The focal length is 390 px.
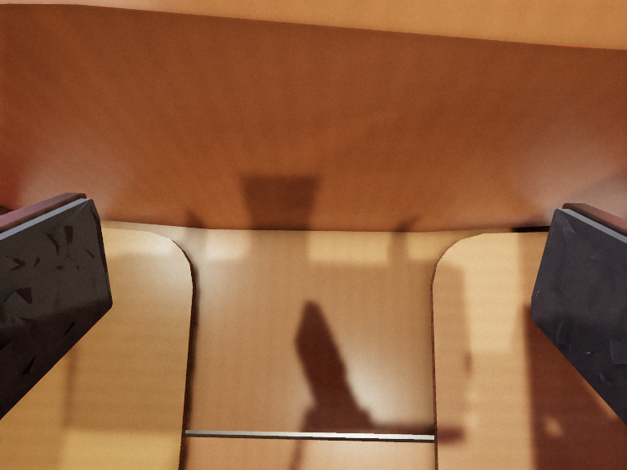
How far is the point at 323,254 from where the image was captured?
191mm

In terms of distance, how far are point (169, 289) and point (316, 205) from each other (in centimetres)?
8.1

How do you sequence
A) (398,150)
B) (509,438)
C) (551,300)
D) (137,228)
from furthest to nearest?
(137,228), (509,438), (398,150), (551,300)

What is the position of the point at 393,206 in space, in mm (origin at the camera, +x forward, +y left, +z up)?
(162, -33, 12)

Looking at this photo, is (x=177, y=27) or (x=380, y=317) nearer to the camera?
(x=177, y=27)

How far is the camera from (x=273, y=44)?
0.084 m

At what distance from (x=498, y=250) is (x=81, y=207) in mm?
171

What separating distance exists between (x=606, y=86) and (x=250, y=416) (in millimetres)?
173

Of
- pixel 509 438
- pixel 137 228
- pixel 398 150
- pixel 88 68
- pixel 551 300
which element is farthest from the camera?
pixel 137 228

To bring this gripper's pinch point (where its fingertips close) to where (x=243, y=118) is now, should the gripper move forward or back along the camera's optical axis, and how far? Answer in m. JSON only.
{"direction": "forward", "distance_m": 0.031}

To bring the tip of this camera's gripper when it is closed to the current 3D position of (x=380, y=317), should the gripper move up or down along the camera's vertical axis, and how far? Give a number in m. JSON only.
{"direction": "down", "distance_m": 0.034}

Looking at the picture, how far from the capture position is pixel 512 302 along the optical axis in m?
0.179

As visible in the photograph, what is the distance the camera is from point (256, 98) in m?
0.101

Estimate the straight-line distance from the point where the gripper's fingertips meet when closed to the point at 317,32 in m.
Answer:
0.046

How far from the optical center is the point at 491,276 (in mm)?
181

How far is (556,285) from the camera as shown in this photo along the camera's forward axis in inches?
2.84

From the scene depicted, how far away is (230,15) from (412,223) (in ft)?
0.415

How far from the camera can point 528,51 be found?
0.262 feet

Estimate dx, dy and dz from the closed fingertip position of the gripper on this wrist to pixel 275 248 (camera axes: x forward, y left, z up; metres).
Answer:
(0.113, 0.020, -0.002)

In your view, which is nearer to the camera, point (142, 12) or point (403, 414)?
point (142, 12)

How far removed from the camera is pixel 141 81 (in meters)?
0.098

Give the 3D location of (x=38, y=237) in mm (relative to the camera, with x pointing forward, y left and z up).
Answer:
(61, 43, 0)

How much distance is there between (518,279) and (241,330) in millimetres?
131

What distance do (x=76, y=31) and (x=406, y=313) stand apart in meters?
0.160

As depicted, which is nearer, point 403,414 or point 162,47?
point 162,47

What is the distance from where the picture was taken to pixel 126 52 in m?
0.090

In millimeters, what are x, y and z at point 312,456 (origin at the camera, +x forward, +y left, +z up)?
(173, 1, -98)
